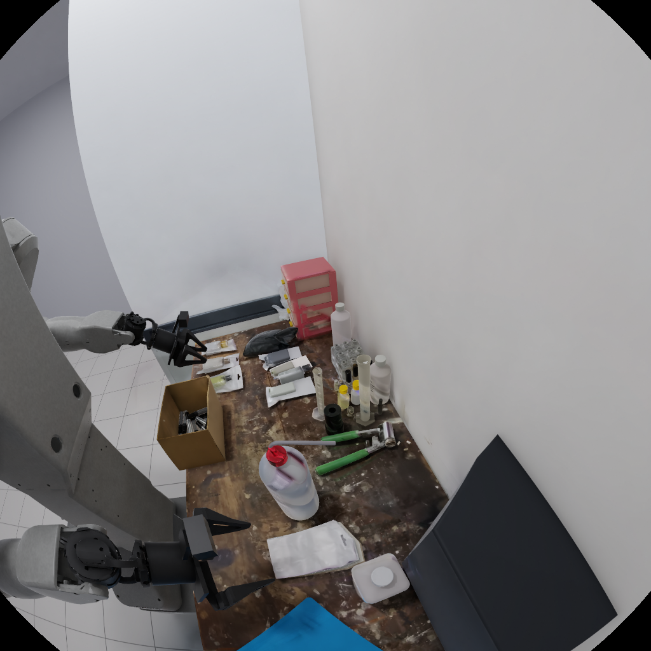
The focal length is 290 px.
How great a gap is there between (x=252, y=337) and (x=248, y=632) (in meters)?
0.89

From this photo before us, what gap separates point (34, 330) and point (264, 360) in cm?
66.0

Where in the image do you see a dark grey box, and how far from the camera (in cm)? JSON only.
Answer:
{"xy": [465, 582], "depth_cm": 18.2}

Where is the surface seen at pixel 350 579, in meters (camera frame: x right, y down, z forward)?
(0.045, 0.458, 0.379)

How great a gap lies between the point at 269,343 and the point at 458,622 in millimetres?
847

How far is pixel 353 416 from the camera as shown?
2.290 feet

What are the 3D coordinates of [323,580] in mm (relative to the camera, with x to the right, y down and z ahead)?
(-3, 462, 382)

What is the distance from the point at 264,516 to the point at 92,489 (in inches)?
14.17

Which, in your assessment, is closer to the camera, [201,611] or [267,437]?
[201,611]

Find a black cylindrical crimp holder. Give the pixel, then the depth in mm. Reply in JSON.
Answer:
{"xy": [332, 417], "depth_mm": 610}

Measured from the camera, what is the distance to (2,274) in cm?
21.8

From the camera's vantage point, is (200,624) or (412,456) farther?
(412,456)

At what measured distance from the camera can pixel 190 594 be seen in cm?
62.0

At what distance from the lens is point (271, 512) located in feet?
1.66

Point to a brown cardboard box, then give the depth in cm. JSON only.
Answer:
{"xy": [212, 451], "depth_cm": 58.5}

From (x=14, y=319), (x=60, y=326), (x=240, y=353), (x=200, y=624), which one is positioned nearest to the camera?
(x=14, y=319)

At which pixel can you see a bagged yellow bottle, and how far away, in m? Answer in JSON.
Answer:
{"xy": [224, 384], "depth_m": 0.810}

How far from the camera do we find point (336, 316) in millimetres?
824

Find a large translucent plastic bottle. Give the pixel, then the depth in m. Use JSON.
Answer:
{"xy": [301, 493], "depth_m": 0.413}

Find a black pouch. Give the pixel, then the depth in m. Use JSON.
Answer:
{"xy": [275, 339], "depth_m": 0.912}

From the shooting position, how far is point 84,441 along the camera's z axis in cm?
38.8

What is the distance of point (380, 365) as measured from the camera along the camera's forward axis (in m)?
0.65

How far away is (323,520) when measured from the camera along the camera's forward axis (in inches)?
19.15
